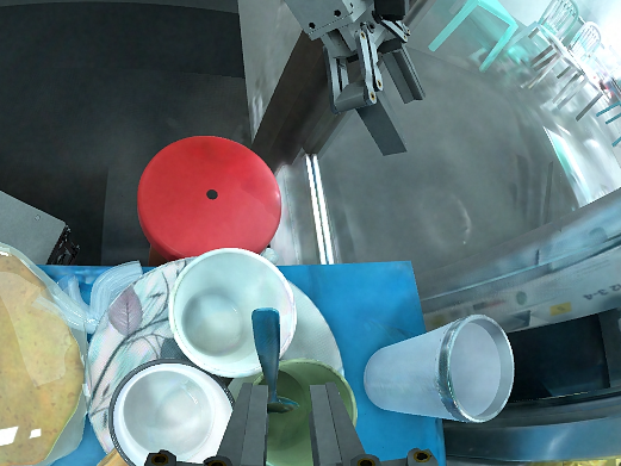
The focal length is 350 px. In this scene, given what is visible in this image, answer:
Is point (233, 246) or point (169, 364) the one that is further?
point (233, 246)

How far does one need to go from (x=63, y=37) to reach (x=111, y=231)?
3.256 feet

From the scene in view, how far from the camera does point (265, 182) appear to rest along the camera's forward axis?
0.693 metres

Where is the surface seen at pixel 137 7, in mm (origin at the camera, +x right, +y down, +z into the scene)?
(-825, -1104, 1326)

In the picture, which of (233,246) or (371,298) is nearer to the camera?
(371,298)

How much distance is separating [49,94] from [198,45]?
0.687 meters

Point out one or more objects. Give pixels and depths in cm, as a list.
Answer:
- white tumbler [432,364]: 24.7 cm
- metal spoon [267,349]: 17.5 cm

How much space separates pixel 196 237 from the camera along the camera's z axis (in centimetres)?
59.3

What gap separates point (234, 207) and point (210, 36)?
120.3cm

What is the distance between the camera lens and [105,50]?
1.162 metres

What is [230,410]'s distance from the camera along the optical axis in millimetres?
208

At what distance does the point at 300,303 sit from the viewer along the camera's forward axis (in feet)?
1.094

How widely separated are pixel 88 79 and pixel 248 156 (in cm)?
93.1

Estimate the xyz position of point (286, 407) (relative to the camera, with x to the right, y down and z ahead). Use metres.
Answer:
(-0.018, 0.148, 0.274)

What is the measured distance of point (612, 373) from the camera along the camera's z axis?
31.4 cm

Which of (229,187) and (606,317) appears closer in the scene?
(606,317)

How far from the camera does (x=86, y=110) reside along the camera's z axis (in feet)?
3.399

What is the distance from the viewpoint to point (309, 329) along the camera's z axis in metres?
0.329
